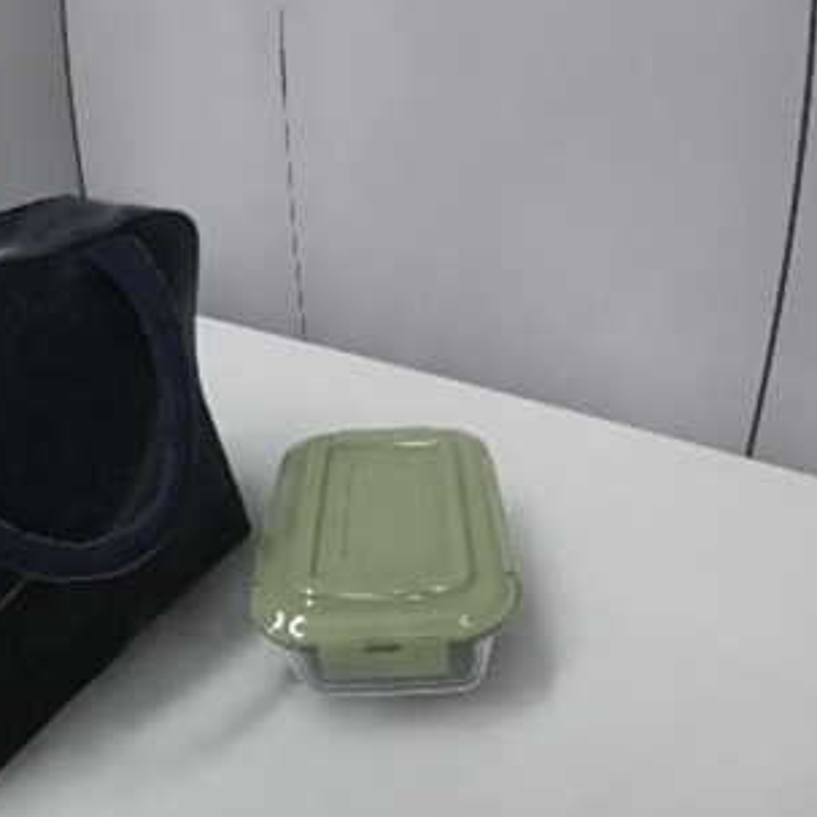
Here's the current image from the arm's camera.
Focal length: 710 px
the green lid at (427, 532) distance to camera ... 11.1 inches
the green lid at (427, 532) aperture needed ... 4.1 inches
